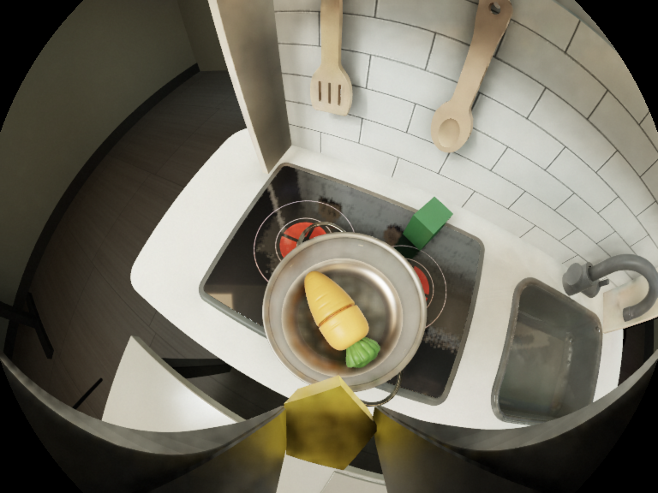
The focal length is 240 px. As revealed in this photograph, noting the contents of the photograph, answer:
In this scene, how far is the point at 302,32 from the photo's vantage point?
16.0 centimetres

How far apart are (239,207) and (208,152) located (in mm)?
1060

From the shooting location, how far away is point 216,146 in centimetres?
109.6

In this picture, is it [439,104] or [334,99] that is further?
[334,99]

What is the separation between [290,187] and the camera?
27.7 cm

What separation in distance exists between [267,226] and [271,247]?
2.6 cm

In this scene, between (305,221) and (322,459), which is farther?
(305,221)

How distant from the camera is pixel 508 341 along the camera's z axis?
19.6cm

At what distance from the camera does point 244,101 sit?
7.32 inches

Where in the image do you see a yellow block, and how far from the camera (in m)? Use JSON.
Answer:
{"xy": [321, 415], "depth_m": 0.079}

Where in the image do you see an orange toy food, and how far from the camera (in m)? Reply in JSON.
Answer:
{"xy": [321, 302], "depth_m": 0.185}

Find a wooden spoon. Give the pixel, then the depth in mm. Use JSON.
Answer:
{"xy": [455, 124], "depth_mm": 165}

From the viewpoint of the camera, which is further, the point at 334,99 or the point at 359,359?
the point at 334,99

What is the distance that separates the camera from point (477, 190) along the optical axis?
23.5 cm

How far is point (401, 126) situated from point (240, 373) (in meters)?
0.792

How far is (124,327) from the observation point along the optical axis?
27.72 inches

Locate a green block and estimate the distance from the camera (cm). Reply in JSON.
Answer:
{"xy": [434, 218], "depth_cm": 21.4}

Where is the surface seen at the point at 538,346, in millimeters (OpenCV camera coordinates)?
(321, 153, 245)

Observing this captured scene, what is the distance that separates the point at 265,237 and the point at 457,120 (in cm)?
21.7

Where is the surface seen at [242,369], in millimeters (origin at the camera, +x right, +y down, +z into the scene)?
(-81, 116, 196)

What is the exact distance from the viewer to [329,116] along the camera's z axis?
24.4 centimetres

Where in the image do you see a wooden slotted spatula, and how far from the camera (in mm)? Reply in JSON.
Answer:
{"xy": [321, 88], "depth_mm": 189}

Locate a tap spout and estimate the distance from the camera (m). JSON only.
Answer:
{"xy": [600, 270], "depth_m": 0.160}
